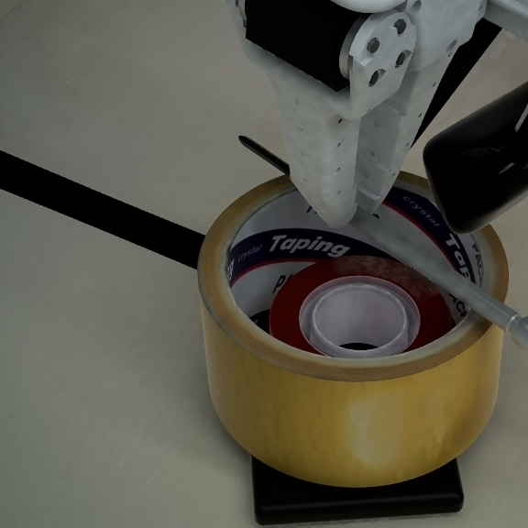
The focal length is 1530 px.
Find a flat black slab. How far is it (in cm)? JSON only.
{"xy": [445, 483], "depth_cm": 45.1}
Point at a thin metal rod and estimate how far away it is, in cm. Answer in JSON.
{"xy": [459, 287], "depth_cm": 42.5}
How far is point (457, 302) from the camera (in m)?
0.483
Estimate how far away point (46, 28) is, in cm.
62.5
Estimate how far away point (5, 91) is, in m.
0.595
